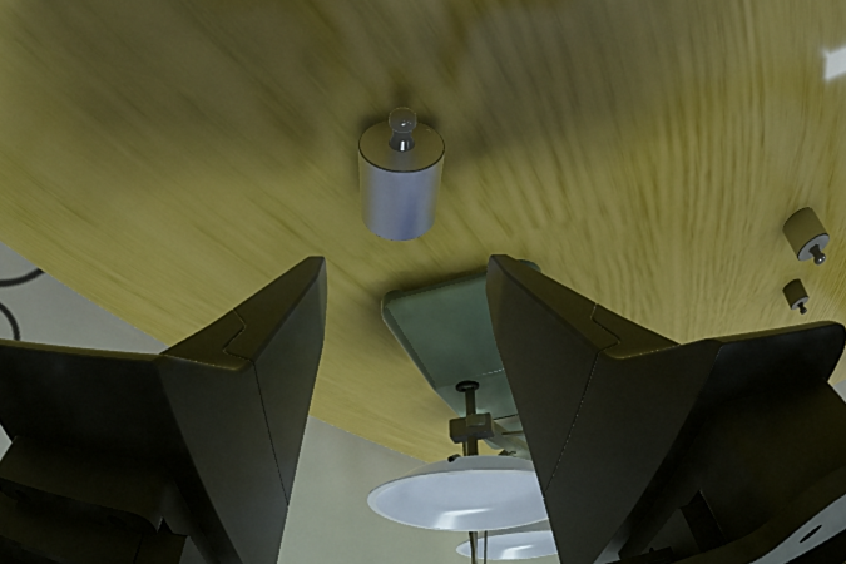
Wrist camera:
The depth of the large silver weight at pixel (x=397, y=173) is 11.5 cm.
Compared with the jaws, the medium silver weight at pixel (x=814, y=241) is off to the right.
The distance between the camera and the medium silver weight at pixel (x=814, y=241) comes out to 14.5 cm.
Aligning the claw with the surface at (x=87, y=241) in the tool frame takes 12.9 cm left and 1.7 cm down.
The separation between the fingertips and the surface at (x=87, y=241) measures 14.2 cm.
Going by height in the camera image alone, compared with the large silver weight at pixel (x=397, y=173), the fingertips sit lower.
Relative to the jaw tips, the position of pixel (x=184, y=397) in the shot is lower.
